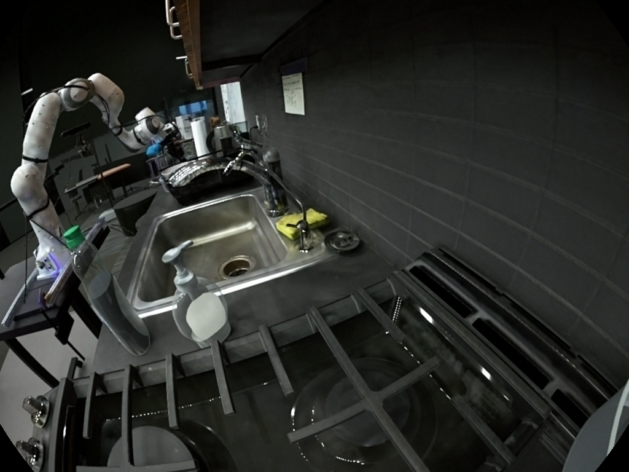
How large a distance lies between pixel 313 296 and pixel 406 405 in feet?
0.87

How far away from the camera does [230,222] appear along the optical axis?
36.35 inches

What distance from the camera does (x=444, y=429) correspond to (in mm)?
181

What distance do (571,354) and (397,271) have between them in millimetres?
239

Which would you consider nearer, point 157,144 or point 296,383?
point 296,383

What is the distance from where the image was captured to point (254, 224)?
0.94 metres

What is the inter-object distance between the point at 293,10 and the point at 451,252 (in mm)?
600

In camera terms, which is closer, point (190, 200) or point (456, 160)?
point (456, 160)

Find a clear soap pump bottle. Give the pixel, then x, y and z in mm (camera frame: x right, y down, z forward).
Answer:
(206,305), at (-149, 96, 318)

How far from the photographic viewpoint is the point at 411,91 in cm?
29.4

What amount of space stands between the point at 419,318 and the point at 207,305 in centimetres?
27.9

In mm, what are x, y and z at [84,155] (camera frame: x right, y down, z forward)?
(-1189, -414, 873)

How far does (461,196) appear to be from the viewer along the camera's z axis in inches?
11.06

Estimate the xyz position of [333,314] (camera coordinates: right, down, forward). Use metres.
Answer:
(0.022, 0.091, 0.282)

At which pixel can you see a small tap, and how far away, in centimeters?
(304,232), 53.3 centimeters

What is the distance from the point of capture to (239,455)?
0.595 feet

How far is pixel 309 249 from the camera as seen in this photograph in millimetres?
552

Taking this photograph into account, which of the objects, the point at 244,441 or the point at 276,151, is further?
the point at 276,151

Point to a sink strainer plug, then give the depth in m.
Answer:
[339, 239], 0.549 m

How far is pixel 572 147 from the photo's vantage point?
0.13 m
